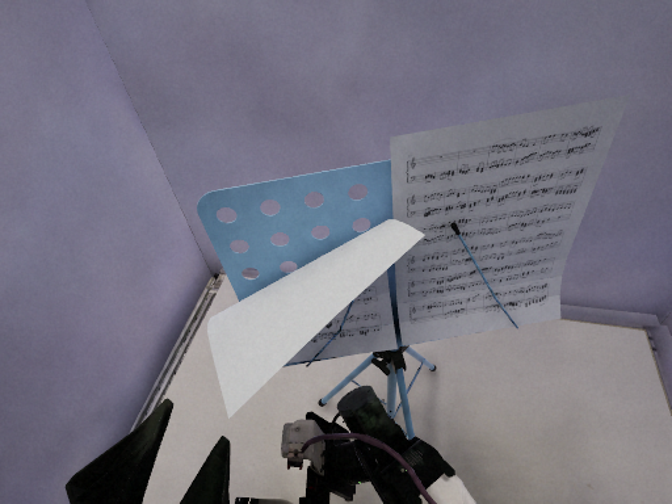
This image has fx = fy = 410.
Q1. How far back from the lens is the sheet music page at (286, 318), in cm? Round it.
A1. Roughly 36 cm.

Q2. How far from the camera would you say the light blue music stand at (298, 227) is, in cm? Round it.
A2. Roughly 42 cm.

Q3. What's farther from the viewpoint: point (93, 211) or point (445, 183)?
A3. Point (93, 211).

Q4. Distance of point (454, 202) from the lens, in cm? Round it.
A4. Roughly 42 cm.

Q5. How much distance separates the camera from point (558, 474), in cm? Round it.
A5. Roughly 80 cm.

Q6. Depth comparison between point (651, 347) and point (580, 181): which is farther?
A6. Point (651, 347).

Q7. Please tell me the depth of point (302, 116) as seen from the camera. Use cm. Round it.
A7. Roughly 82 cm.

